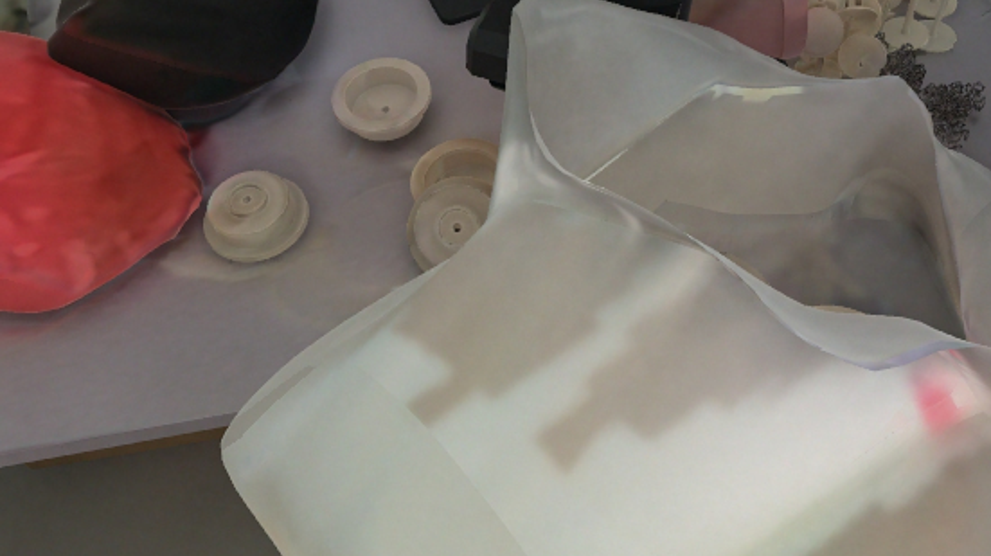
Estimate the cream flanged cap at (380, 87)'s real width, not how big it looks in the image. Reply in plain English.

Close to 0.072 m.

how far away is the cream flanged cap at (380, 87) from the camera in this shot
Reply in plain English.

That's 0.746 m.

